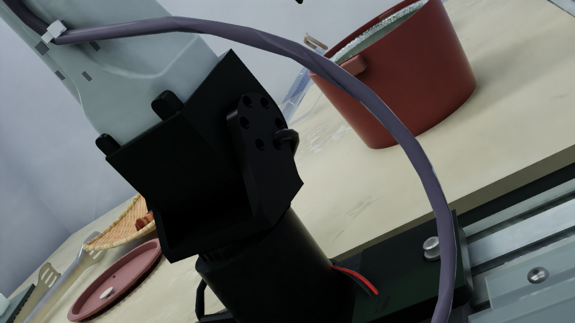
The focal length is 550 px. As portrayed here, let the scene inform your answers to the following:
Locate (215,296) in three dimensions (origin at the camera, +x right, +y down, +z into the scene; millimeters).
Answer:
(-61, 116, 474)

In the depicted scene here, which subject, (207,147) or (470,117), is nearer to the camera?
(207,147)

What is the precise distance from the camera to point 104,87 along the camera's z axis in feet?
0.88

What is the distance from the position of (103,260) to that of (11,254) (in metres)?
0.44

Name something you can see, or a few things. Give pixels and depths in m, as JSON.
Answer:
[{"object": "dusty red round disc", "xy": [117, 282], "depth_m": 0.702}, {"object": "clear lid", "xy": [287, 111], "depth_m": 0.791}]

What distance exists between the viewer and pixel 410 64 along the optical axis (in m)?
0.48

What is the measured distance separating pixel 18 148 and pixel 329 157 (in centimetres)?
94.6

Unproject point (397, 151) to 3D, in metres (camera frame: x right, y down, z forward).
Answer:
(0.100, -0.009, 0.505)

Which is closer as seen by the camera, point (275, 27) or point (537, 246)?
point (537, 246)

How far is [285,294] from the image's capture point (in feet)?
0.93

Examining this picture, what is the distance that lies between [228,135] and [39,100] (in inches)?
42.47

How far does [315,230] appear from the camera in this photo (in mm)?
465

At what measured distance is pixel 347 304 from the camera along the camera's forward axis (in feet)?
0.97

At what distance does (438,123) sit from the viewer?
0.50 m

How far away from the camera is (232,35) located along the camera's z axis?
0.686 feet

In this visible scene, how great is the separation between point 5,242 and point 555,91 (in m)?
1.15

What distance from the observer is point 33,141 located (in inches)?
49.82

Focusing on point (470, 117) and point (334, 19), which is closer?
point (470, 117)
